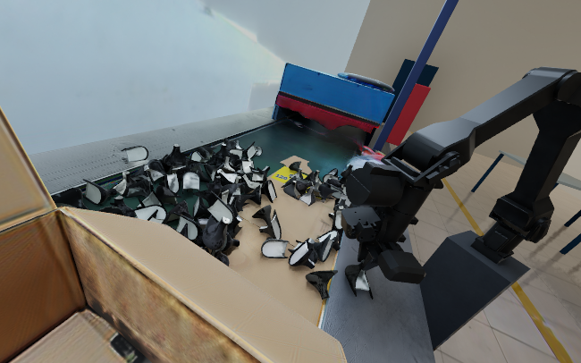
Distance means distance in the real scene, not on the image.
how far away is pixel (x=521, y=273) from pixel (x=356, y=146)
roughly 113.1 cm
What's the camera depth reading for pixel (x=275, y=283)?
It's 44.7 cm away.
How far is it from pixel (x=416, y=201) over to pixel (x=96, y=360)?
45.5 cm
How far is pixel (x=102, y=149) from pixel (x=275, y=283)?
63.4 cm or so.
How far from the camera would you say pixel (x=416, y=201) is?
Somewhere near 37.5 cm.
